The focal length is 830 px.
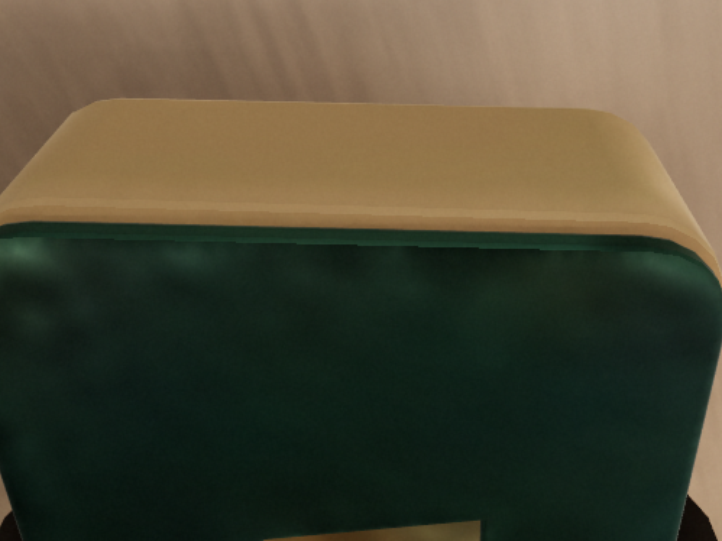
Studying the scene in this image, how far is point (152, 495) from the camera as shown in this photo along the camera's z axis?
8.4 cm

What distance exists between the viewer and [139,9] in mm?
139

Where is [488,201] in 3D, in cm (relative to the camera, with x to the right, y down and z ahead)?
(1.1, -0.6, 7.3)

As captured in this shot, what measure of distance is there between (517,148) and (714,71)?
7.8cm

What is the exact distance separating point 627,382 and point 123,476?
0.05 metres

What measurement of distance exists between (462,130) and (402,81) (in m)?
0.06

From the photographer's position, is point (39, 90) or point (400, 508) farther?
point (39, 90)

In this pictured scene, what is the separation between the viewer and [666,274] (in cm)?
6.8

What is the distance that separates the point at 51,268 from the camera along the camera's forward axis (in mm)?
70

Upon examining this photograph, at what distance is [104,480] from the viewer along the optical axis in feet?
0.27

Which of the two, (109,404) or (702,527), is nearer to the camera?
(109,404)

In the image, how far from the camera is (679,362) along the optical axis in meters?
0.07

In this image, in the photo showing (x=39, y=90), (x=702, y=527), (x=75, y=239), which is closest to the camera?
(x=75, y=239)

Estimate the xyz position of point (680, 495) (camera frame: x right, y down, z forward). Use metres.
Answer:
(0.032, 0.022, 0.082)

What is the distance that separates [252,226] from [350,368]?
1.5 centimetres

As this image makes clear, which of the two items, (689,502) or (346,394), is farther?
(689,502)

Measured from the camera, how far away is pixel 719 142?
0.15 m

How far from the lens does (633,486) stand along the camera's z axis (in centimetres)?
8.1

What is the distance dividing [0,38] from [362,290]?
10.4cm

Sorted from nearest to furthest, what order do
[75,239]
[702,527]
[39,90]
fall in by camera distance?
1. [75,239]
2. [702,527]
3. [39,90]

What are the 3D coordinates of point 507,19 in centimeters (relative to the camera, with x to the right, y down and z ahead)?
(2.5, -4.2, 13.7)

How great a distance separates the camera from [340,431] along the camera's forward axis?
3.09 inches

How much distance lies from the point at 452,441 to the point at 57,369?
37 millimetres
